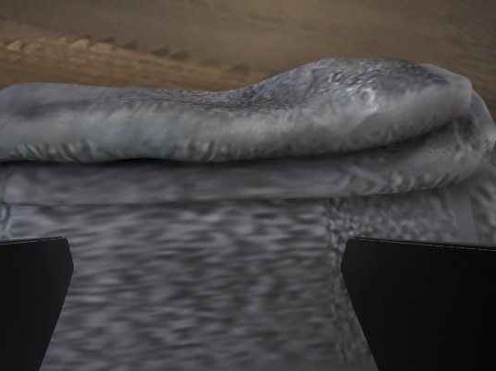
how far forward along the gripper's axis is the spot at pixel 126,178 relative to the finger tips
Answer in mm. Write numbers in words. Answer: thirty-six millimetres
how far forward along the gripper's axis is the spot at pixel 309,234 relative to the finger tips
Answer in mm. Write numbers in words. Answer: twenty-three millimetres
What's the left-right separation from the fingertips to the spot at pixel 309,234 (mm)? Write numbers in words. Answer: right thirty-five millimetres
